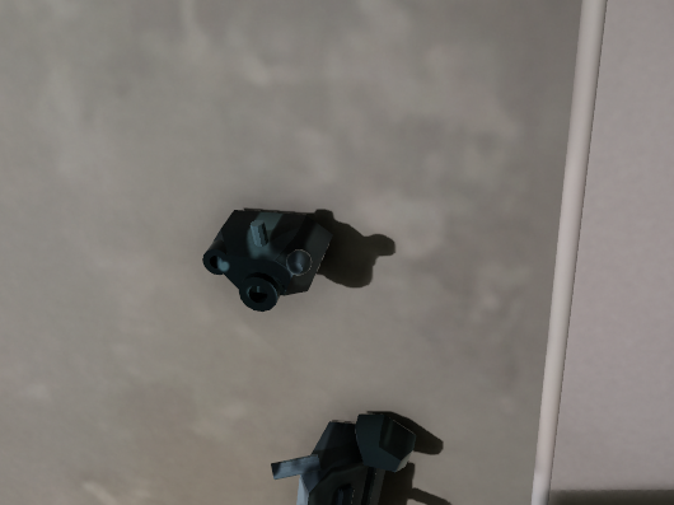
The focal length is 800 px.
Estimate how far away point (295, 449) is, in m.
0.151
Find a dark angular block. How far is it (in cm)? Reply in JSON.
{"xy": [335, 504], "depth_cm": 13.8}
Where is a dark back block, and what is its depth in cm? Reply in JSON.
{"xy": [248, 256], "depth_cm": 11.5}
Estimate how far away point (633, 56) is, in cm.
9.6
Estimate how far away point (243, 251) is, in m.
0.116
